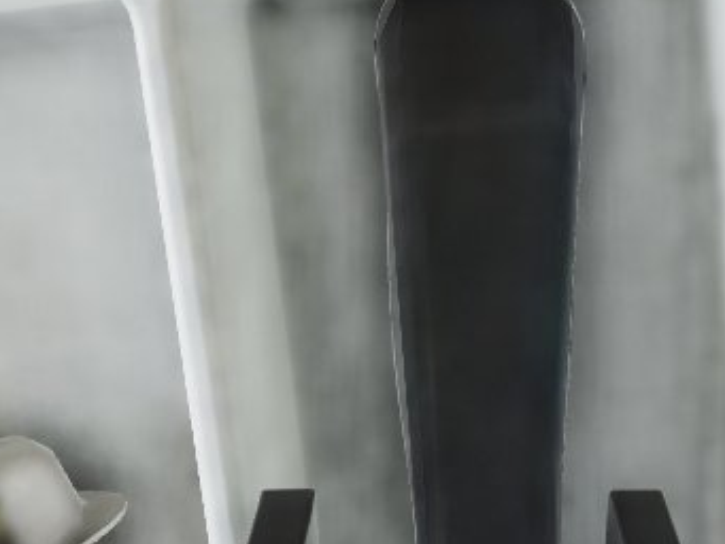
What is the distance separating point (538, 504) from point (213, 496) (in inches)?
2.10

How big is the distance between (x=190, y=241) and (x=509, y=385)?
57 millimetres

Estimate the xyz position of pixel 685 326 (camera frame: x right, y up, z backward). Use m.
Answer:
(0.059, -0.010, -0.245)

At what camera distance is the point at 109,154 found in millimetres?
248

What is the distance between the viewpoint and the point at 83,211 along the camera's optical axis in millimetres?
251

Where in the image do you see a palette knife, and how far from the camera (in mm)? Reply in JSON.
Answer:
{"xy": [453, 62], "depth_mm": 220}

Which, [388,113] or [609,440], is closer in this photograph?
[388,113]

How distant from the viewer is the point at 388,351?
0.251 m

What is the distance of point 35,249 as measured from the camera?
0.253 metres

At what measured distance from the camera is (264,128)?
0.239 metres

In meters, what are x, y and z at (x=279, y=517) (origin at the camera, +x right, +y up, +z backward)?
(-0.010, -0.031, -0.174)

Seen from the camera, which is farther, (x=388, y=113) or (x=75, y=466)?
(x=75, y=466)

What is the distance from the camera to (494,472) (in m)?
0.223

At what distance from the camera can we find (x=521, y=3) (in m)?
0.218

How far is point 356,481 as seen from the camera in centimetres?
25.7

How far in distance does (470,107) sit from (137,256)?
71 mm
